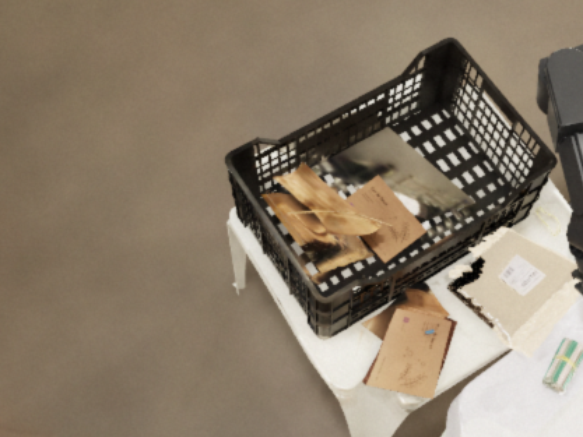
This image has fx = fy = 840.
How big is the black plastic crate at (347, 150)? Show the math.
Real size ≈ 60.5 cm
Edges: (265, 254), (511, 105)
Size in the image = sqrt((511 - 265)^2 + (254 - 105)^2) = 288 px
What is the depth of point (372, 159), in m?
1.956
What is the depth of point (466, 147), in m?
1.982
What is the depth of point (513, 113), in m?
1.749
